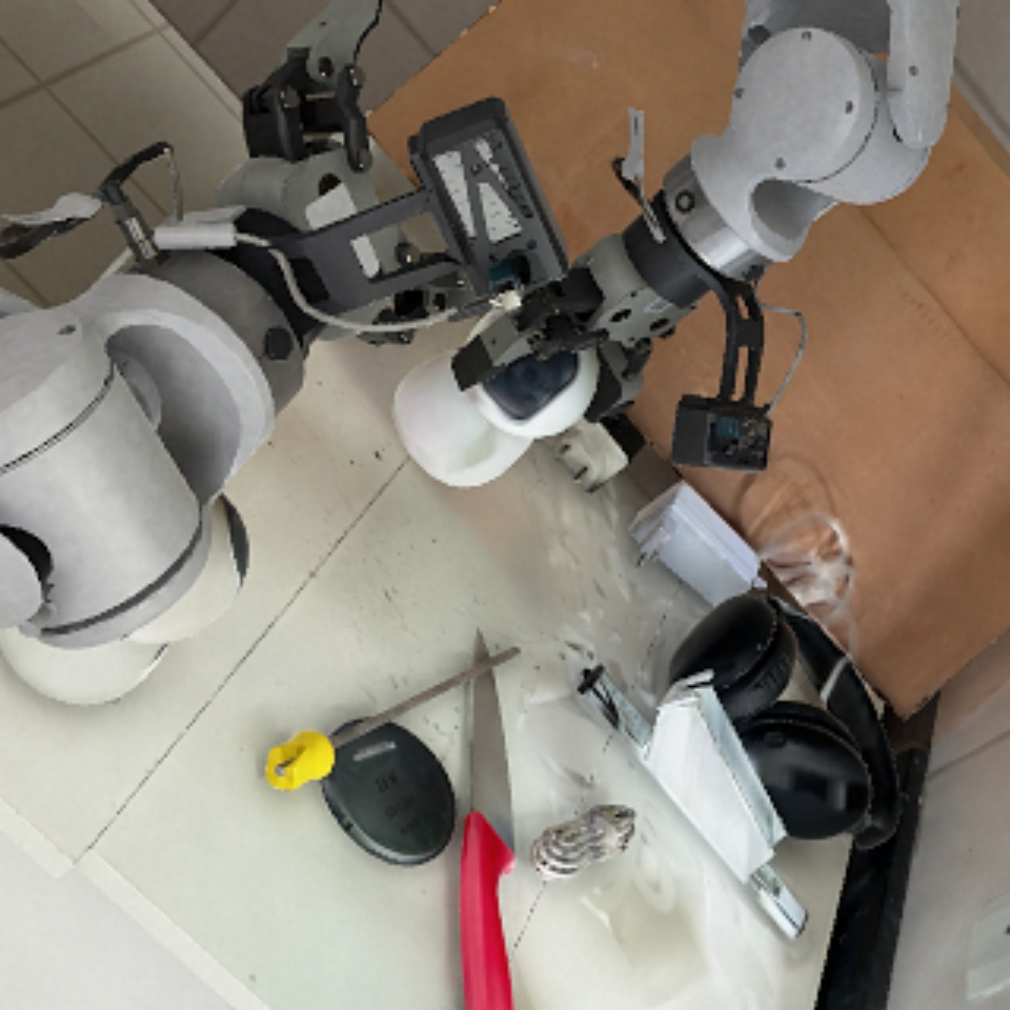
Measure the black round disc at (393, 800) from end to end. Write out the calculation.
True span ~ 7.4 cm
Endpoints: (358, 738), (427, 861)
Apparent span = sqrt((427 - 358)**2 + (861 - 738)**2) = 141 px
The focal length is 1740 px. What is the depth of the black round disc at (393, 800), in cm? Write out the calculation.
Depth = focal length * true span / apparent span = 1740 * 7.4 / 141 = 91.3 cm
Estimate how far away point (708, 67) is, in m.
1.22
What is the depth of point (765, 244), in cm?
91.8
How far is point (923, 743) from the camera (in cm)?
135.4
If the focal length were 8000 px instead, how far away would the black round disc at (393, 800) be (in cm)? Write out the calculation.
Depth = focal length * true span / apparent span = 8000 * 7.4 / 141 = 419.9 cm
